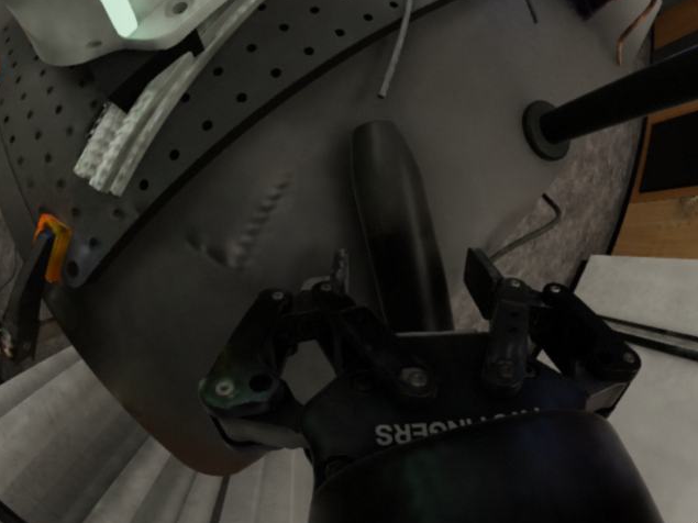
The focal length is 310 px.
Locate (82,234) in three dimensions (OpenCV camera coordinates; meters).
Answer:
(-0.164, -0.013, 0.143)

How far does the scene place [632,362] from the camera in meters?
0.069

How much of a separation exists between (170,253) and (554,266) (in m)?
1.483

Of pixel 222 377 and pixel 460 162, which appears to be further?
pixel 460 162

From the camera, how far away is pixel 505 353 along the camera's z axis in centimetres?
8.0

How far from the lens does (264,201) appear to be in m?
0.176

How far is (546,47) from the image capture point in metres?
0.204

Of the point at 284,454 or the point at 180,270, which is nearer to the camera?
the point at 180,270

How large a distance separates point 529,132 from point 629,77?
94 millimetres

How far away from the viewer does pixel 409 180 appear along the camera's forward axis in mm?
150

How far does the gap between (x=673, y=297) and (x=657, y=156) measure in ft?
3.296

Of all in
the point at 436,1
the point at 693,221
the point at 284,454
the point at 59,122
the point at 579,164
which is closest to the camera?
the point at 59,122

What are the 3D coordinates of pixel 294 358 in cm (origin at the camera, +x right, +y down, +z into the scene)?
(-3.4, 6.1, 18.6)

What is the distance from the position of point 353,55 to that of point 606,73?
30.2 centimetres

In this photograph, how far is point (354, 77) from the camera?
17.9 cm

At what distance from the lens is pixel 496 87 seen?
196 mm

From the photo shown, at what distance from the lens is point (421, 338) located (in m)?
0.098
